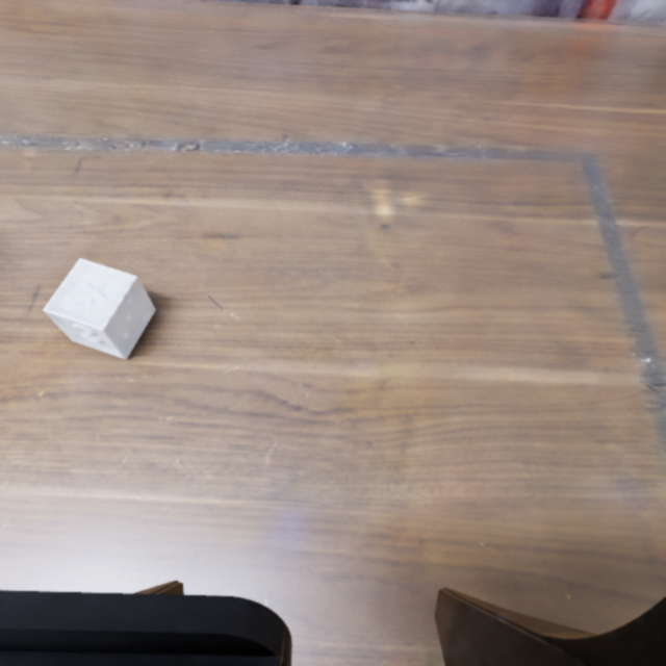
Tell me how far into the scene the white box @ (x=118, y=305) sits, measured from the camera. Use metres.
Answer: approximately 0.381 metres
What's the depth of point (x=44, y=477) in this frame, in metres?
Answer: approximately 0.372 metres
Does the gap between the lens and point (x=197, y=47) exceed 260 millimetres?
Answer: yes
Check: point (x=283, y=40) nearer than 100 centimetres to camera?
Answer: yes
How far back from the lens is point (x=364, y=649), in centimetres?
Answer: approximately 32.8 centimetres
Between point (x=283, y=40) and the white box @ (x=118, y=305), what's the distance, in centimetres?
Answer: approximately 43.7 centimetres
